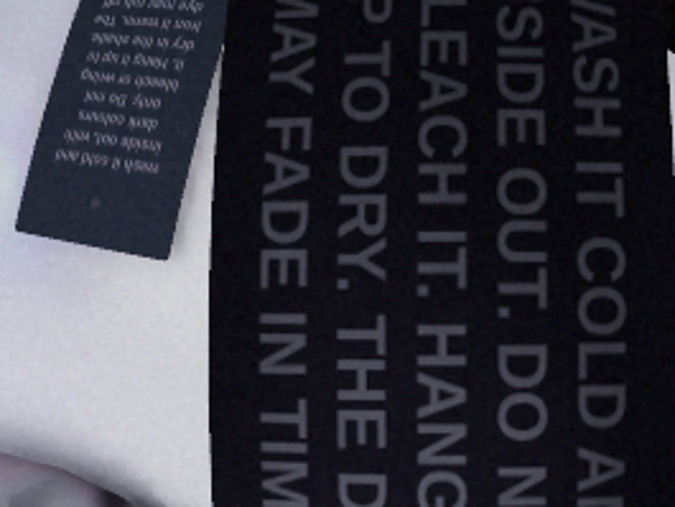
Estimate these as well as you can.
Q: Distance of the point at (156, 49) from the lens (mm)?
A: That's 222 millimeters.
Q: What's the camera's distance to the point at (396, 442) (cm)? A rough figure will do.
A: 7 centimeters from the camera.
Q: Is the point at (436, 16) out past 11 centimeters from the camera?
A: no
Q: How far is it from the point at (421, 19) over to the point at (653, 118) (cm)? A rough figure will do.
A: Close to 3 centimeters.
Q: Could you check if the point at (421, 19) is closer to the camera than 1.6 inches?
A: no
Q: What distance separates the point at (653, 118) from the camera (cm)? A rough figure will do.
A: 7 centimeters, roughly.
